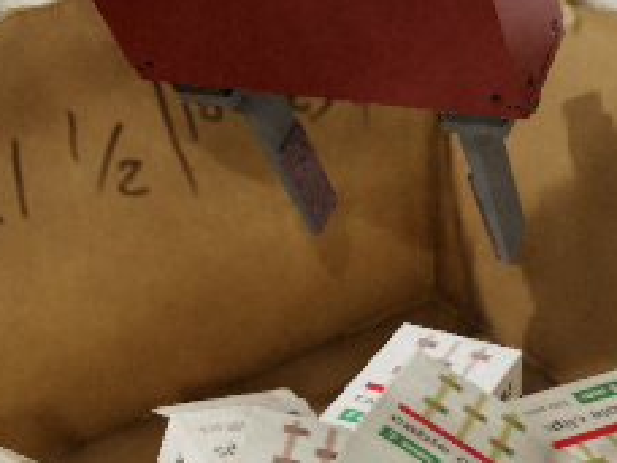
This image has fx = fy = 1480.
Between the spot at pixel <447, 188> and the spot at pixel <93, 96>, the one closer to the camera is the spot at pixel <93, 96>.
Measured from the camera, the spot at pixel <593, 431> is 0.59 meters away.
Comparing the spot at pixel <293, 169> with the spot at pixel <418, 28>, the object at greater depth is the spot at pixel <293, 169>.
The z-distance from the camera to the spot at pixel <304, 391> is 0.72 meters.
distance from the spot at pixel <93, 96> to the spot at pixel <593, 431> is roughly 0.25 meters
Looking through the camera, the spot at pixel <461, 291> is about 0.76 meters away.
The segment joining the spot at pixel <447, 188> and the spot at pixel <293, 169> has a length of 0.14 meters.
